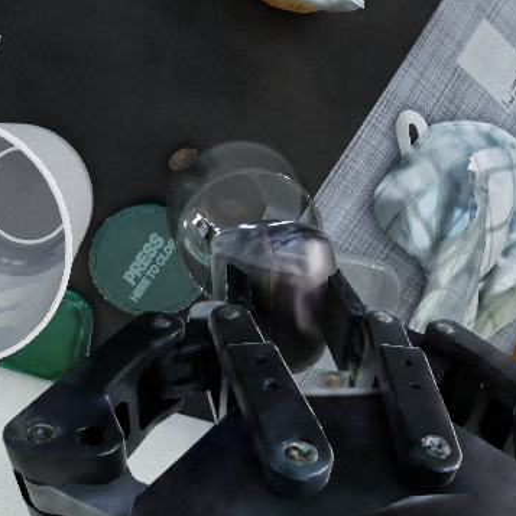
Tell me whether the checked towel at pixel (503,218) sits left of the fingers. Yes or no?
No.
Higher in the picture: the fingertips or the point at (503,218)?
The point at (503,218) is higher in the picture.
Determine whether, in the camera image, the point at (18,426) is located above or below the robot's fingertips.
The point at (18,426) appears below the robot's fingertips in the camera image.
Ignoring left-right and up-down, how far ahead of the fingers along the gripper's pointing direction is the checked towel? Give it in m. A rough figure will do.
Close to 0.14 meters.
